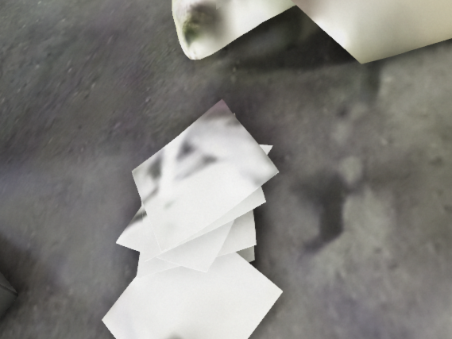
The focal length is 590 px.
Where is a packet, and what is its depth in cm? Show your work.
Pixel: (182, 175)
Edges: (147, 215), (250, 135)
Span in the image = sqrt((250 - 147)^2 + (215 - 135)^2) = 130 px
Actual span ≈ 4.9 cm
Distance from the camera = focal length * actual span / span in the image = 590 * 4.9 / 130 = 22.2 cm
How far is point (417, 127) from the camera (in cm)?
20.8
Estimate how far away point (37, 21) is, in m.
0.401
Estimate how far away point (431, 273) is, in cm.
17.7
